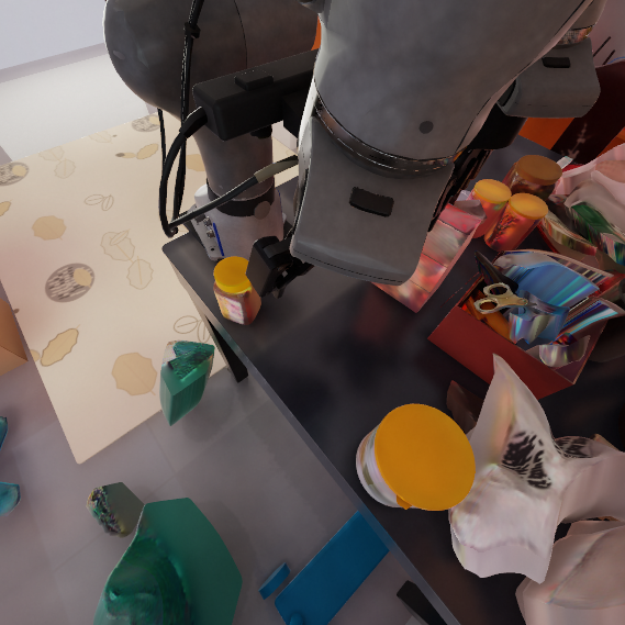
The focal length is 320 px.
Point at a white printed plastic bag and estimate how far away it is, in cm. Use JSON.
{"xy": [523, 511], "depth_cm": 32.7}
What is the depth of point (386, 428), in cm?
34.4
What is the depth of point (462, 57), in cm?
10.4
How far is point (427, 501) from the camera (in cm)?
30.9
